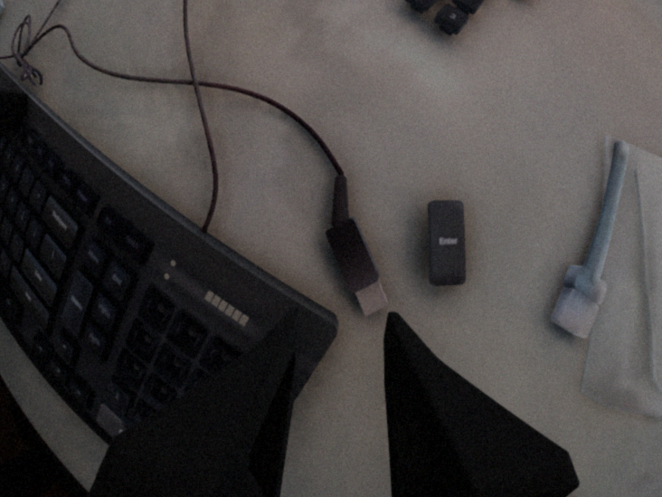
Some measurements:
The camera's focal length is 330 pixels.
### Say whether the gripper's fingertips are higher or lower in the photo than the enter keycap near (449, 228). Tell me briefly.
In the photo, the gripper's fingertips appear lower than the enter keycap near (449, 228).

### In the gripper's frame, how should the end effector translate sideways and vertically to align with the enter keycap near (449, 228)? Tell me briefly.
It's 4.5cm right and 1.4cm up.

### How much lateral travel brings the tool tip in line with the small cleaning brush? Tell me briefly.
Best guess: 11.1cm right.

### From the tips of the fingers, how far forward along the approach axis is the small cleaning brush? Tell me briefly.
2.1cm.

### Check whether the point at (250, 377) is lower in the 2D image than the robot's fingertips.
Yes.

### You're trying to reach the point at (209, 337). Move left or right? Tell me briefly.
I'd say left.

